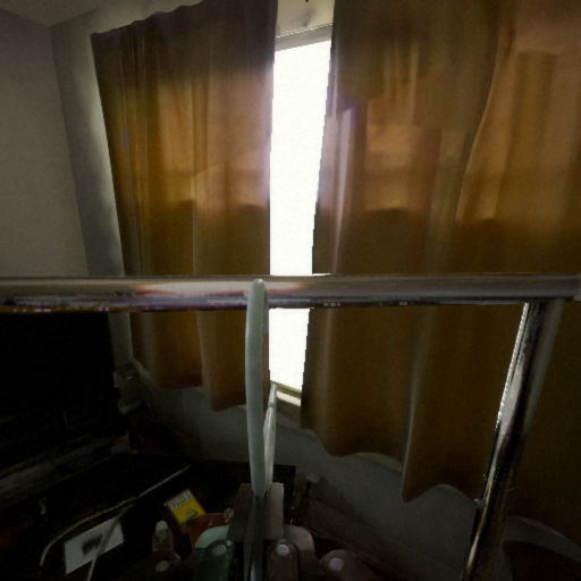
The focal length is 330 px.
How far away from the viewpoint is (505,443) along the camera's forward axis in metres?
0.287

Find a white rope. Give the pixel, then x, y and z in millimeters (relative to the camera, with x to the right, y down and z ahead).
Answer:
[111, 500], at (-740, 871, 1352)

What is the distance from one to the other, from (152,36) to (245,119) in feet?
1.797

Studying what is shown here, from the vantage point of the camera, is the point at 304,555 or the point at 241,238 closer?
the point at 304,555

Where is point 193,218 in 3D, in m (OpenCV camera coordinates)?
(-0.427, -0.317, 1.437)

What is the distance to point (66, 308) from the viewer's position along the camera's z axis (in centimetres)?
20.0

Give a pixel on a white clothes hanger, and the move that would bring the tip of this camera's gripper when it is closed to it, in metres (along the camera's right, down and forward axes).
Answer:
(266, 441), offset (-0.001, -0.013, 0.037)

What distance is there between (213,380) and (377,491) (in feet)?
2.959

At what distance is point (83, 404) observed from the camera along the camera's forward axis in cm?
168.1

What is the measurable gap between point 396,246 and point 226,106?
31.51 inches

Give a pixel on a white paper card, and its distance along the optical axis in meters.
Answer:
(78,552), 1.165 meters

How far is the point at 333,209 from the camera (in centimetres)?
109.9

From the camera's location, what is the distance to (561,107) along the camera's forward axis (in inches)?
29.99

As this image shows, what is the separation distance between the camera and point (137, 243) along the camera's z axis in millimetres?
1588

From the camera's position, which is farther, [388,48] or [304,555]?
[388,48]

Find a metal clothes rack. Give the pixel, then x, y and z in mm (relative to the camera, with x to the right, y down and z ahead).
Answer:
[34,291], at (-152, 0, 194)

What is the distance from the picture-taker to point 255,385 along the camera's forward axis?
0.378ft

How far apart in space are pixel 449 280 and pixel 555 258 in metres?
0.801

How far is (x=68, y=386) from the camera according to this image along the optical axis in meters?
1.662

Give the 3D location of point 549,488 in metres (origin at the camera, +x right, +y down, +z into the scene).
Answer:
(0.798, 0.609, 1.005)
